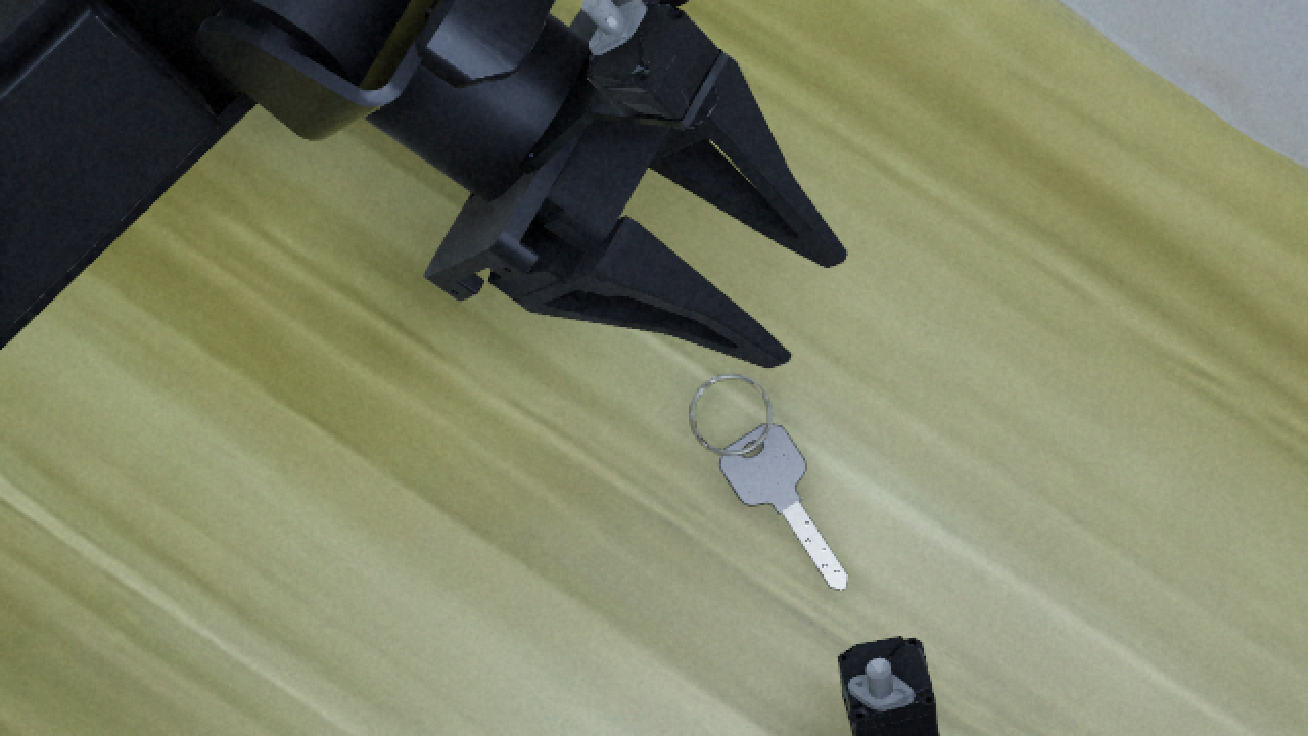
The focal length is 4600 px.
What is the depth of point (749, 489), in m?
1.535
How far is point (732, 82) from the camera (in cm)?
135.0
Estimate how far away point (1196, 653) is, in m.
1.525
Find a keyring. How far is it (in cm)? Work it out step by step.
Pixel: (777, 471)
Edges: (748, 504), (807, 462)
Apparent size = √((807 − 748)² + (504 − 462)²) = 72 px
True size ≈ 2.4 cm
Distance = focal length × true size ÷ apparent size = 4600 × 2.4 ÷ 72 = 153.3 cm
